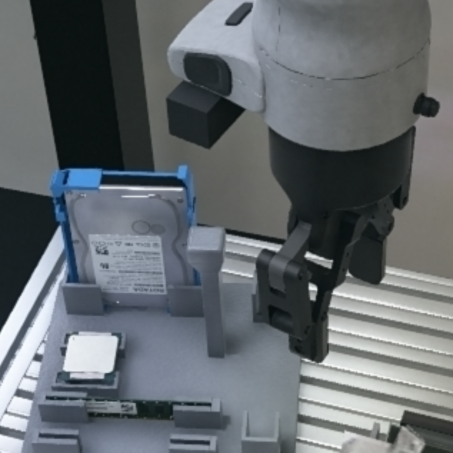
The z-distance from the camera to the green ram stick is 1.20 metres.
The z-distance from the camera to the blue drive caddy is 1.24 metres.
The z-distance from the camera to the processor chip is 1.23 metres.
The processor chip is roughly 0.04 metres across.
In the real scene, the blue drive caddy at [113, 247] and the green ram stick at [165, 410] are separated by 0.14 metres, point to point.
